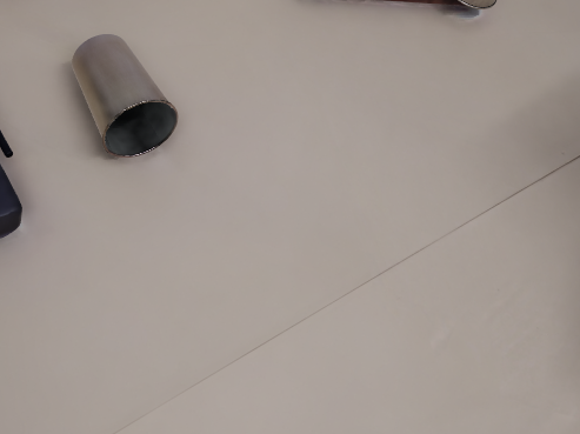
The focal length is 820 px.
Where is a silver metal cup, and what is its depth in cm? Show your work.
Pixel: (139, 114)
Edges: (78, 47), (155, 148)
Apparent span = √((155 − 78)² + (148 − 47)²) = 127 px
True span ≈ 9.6 cm
Distance from the camera = focal length × true span / apparent span = 820 × 9.6 / 127 = 62.0 cm
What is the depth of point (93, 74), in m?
0.614
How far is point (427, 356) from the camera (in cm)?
62.0
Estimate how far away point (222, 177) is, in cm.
65.3
